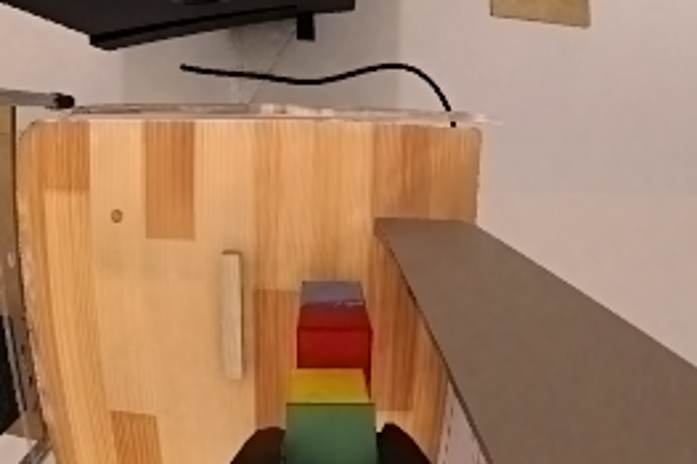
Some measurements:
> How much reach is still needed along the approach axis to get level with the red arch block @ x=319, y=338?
around 3.9 cm
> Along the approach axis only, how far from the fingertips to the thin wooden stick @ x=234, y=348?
around 10.3 cm
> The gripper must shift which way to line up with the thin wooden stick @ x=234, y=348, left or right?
left
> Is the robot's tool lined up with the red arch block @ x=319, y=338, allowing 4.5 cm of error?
yes
